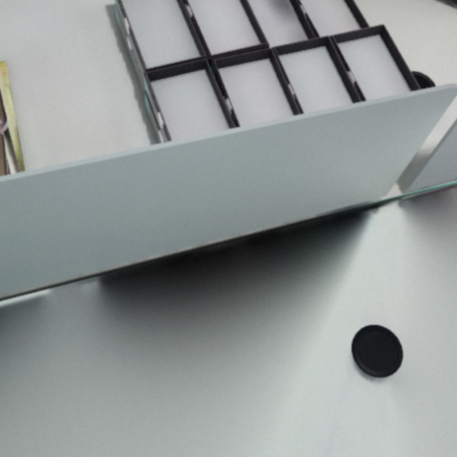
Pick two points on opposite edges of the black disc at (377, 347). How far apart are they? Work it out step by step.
Real span ≈ 7.5 cm
Edge pixels: (377, 325), (377, 377)
Span in the image = 377 - 325 = 52 px
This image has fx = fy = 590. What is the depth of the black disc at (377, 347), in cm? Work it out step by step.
Depth = focal length * real span / span in the image = 590 * 7.5 / 52 = 85.1 cm
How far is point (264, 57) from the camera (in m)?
1.00
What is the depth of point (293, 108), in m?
0.95
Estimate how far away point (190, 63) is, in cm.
95.0
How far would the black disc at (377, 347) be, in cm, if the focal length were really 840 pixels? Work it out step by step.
Depth = focal length * real span / span in the image = 840 * 7.5 / 52 = 121.2 cm
